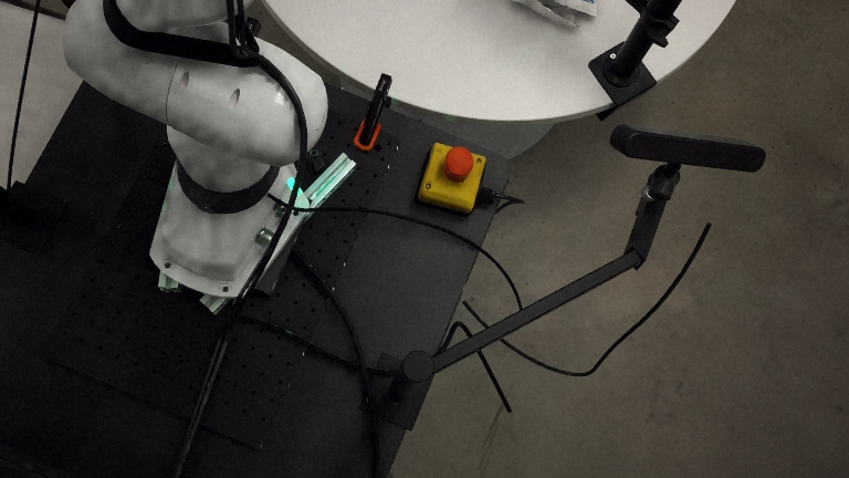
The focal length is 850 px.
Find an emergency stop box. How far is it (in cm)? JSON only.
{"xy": [442, 188], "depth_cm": 111.9}
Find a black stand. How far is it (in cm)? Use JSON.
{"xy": [619, 64], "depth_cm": 128.5}
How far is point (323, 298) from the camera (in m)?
1.122
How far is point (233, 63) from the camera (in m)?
0.729
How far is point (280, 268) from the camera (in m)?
1.099
